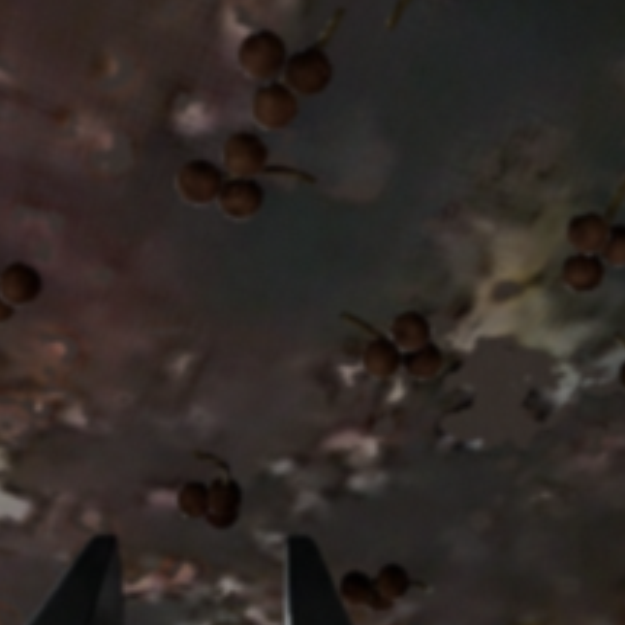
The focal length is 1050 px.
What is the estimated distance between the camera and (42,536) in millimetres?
148

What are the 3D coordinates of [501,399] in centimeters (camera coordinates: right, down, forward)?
(2.3, 1.0, 13.5)

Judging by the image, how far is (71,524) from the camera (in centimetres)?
14.6

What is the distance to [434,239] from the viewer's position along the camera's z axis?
115mm

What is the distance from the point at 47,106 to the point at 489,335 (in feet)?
0.192

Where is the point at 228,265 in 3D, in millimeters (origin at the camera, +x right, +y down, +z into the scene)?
(-9, -5, 112)

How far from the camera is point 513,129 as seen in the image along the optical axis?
109mm

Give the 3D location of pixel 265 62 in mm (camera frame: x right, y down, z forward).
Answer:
(-4, -23, 95)

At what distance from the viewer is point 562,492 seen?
0.488 feet

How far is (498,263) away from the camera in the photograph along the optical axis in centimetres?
11.9

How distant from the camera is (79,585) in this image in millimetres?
116

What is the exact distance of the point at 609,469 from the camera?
5.80 inches

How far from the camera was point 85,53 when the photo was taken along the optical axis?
96 millimetres
